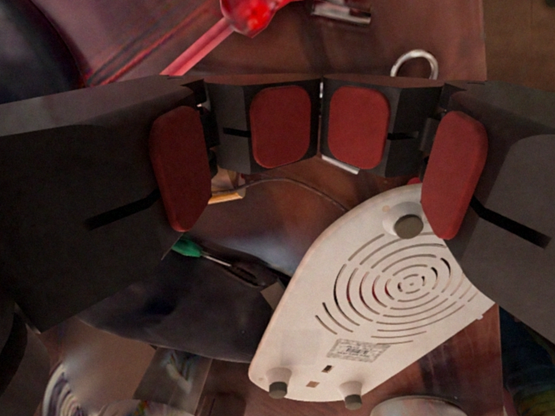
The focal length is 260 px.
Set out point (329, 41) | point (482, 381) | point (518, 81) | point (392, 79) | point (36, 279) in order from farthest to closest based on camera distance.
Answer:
point (518, 81)
point (482, 381)
point (329, 41)
point (392, 79)
point (36, 279)

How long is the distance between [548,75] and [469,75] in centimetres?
95.5

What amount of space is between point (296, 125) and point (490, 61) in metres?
0.939

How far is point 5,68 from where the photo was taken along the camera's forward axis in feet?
0.440

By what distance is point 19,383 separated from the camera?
48mm

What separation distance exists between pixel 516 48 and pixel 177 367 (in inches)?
41.94

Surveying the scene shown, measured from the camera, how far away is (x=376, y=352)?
0.249m

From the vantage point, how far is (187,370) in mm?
254

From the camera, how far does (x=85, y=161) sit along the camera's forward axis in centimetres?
5.4

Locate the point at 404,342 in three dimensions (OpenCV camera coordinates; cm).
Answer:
(11.9, 12.2, 24.1)

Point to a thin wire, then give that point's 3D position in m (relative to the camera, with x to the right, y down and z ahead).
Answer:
(300, 183), at (0.018, -0.018, 0.179)

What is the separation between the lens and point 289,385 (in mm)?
278

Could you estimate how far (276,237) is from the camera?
218 mm

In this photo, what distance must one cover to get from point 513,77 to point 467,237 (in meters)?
1.012

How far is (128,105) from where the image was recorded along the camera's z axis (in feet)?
0.207

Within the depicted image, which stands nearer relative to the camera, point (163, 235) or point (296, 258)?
point (163, 235)

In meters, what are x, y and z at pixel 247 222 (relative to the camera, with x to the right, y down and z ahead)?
(-0.022, 0.010, 0.214)

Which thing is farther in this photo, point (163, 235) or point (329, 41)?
point (329, 41)
